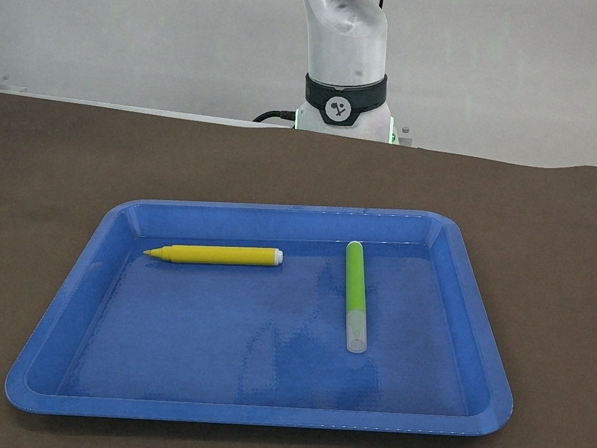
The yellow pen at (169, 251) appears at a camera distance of 552 millimeters.
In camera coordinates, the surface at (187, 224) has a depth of 592 millimeters.
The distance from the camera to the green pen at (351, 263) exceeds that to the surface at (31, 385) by 129 millimeters.
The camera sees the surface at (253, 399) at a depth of 422 millimeters.
